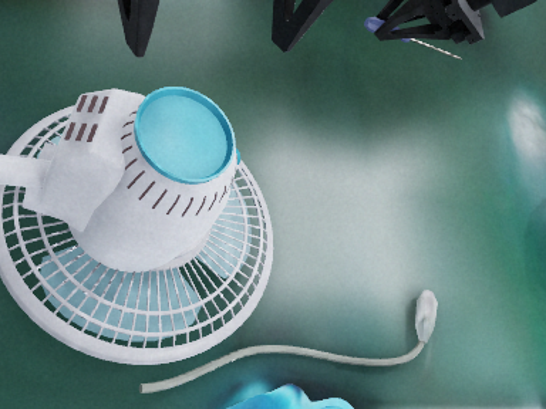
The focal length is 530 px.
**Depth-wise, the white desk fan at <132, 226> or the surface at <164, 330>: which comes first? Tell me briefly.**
The white desk fan at <132, 226>.

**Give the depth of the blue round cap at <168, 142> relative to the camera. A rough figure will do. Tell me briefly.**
Depth: 29 centimeters.

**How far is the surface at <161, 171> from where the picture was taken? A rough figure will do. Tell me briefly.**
28 centimeters or so.

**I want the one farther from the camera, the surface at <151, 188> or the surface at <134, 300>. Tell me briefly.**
The surface at <134, 300> is the farther one.

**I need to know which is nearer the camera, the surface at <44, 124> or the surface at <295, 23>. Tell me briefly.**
The nearer one is the surface at <295, 23>.

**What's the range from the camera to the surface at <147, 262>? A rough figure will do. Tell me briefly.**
36 centimeters or so.

